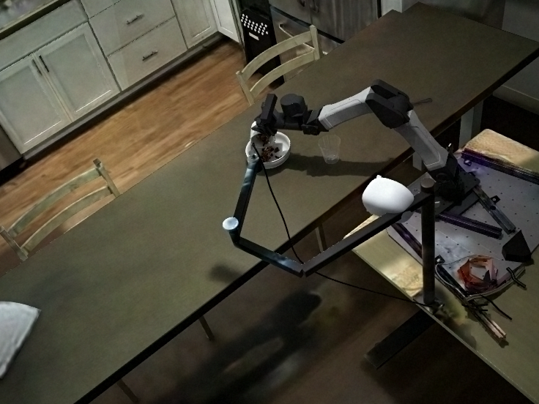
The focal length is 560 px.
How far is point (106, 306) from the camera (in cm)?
180.7
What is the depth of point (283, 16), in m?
3.12
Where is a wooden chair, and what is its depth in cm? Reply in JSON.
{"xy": [305, 59], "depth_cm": 257.1}
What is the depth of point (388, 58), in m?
2.24
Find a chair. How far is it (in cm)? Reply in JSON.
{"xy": [51, 197], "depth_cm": 222.3}
